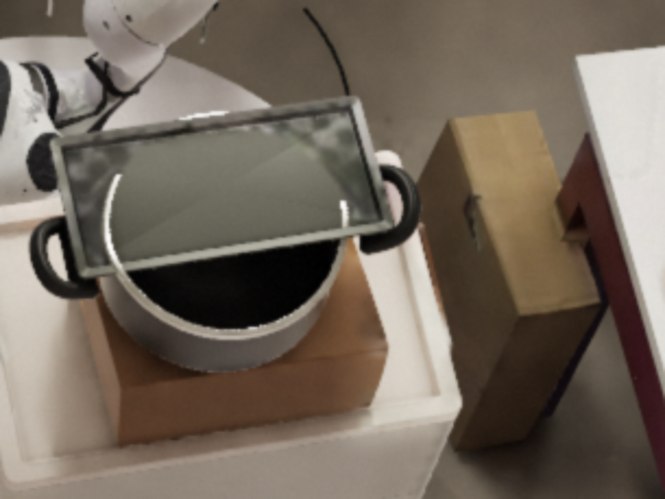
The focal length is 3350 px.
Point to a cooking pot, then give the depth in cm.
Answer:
(219, 323), 320.0 cm

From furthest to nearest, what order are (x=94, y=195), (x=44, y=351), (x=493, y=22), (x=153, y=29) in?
(x=493, y=22) > (x=153, y=29) > (x=44, y=351) > (x=94, y=195)

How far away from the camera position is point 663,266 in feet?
14.353

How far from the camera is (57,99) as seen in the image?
4029 mm

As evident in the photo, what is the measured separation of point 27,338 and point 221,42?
1.974 m

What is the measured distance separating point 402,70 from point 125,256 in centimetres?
224.3

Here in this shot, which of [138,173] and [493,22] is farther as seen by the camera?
[493,22]

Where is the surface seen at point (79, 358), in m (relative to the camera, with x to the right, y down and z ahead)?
(-0.253, 0.109, 3.351)

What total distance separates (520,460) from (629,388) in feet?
0.699

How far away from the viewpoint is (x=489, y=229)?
4.679 meters

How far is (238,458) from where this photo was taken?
334.7 cm

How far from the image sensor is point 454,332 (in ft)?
16.084

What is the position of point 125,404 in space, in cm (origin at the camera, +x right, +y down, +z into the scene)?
(-19.9, 14.8, 320.7)

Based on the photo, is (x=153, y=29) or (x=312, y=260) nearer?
(x=312, y=260)

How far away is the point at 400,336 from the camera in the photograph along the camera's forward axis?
340.6cm

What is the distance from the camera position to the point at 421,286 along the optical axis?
134.58 inches

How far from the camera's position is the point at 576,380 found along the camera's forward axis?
5.119 metres
